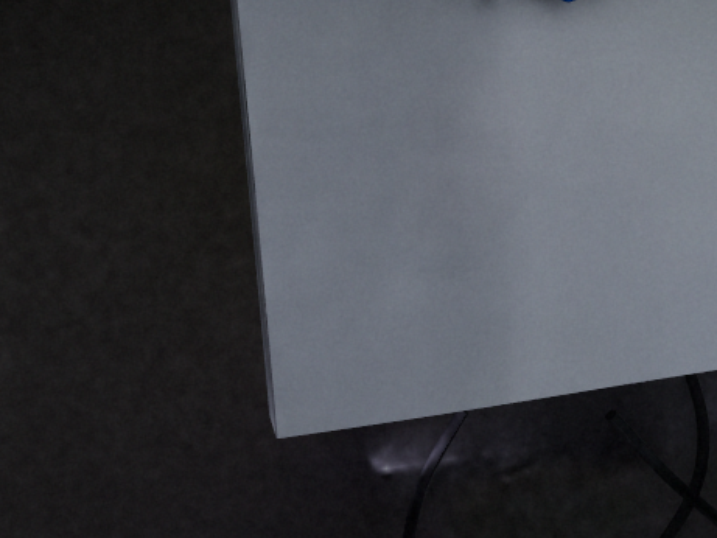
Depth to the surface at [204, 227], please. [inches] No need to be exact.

39 inches

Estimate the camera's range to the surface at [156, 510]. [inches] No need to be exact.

41 inches

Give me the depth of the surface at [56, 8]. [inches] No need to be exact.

35 inches

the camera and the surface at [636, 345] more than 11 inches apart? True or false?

true

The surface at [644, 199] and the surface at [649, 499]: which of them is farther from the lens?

the surface at [649, 499]

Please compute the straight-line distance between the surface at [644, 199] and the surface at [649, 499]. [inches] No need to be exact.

33 inches

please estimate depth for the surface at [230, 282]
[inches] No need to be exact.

39 inches

